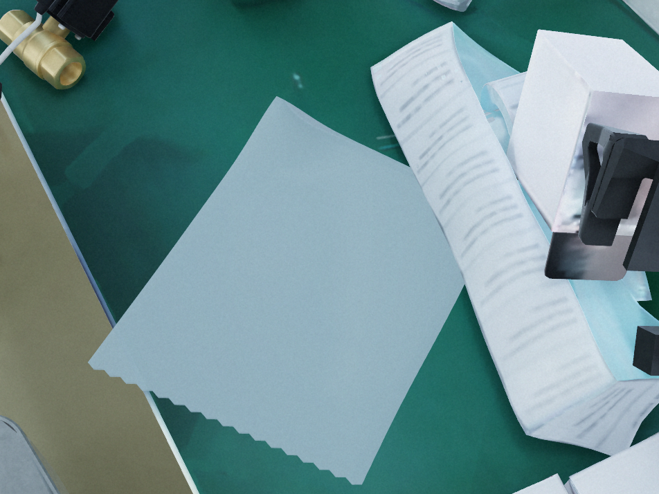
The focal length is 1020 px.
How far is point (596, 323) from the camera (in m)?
0.738
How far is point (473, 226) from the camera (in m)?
0.738
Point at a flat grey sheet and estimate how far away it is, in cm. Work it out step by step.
Pixel: (295, 277)
Opposite edges: (184, 232), (426, 356)
Span in pixels = √((426 - 184)² + (356 - 232)²) = 272 px
True span ≈ 20.1 cm
Distance from the camera = focal length × true span / span in pixels = 1020 × 20.1 / 272 = 75.4 cm
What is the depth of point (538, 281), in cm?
70.9
